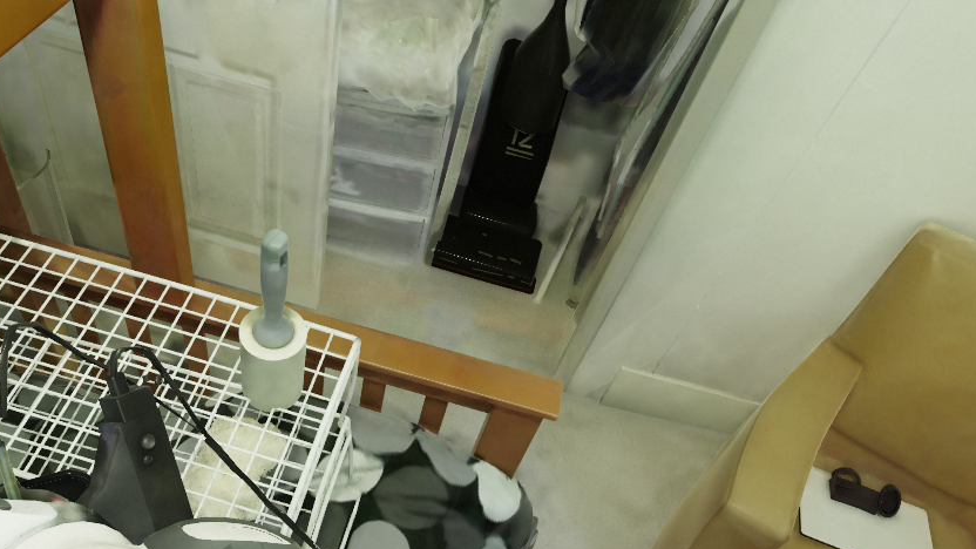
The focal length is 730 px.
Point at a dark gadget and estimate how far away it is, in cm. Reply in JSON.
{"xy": [856, 497], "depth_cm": 162.8}
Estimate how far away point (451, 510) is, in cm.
110.4
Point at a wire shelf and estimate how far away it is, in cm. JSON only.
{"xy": [316, 455], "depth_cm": 71.8}
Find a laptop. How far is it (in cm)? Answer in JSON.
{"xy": [889, 547], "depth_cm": 159.1}
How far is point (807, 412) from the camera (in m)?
1.509
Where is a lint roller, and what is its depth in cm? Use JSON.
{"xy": [282, 373], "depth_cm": 68.4}
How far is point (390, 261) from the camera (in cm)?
250.8
